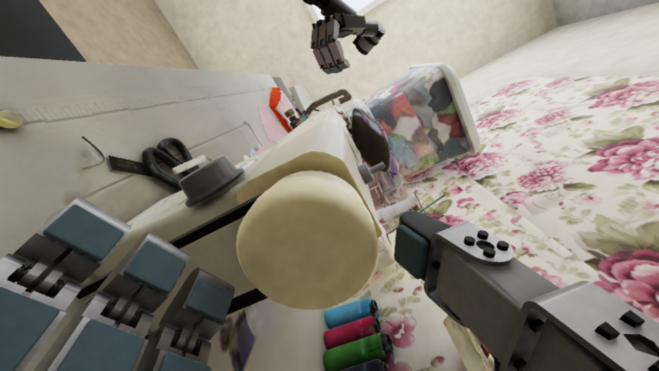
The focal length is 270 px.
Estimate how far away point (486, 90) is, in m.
1.548
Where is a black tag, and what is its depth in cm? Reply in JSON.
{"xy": [119, 166], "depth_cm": 27.6}
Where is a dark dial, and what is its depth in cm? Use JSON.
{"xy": [202, 182], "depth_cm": 18.7}
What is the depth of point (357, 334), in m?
0.487
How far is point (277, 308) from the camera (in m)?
0.418
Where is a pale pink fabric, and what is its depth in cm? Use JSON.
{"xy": [270, 129], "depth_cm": 77.5}
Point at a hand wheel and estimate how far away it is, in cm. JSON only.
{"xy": [319, 219], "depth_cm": 13.2}
